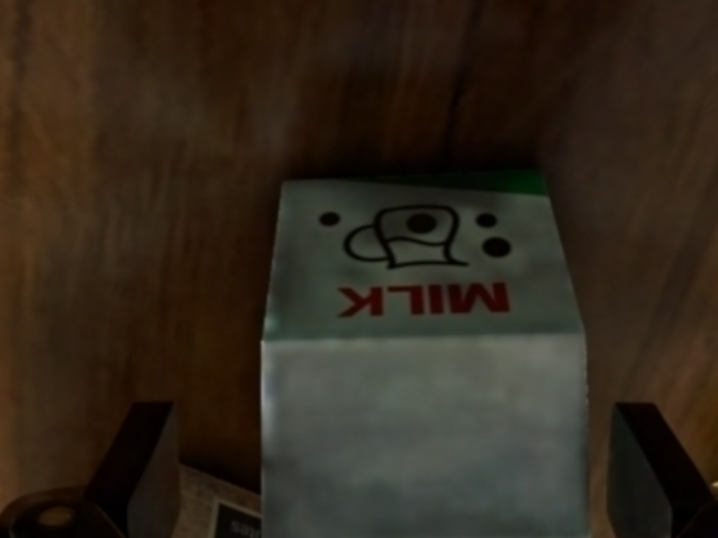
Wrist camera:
Of the spot at pixel x=644, y=224 and the house shaped box located at x=420, y=323, is the latter farther from the camera? no
Please tell me the depth of the spot at pixel x=694, y=144 as seen from the camera. 0.21 m
The spot at pixel x=37, y=480 or the spot at pixel x=675, y=40, farther from camera? the spot at pixel x=37, y=480
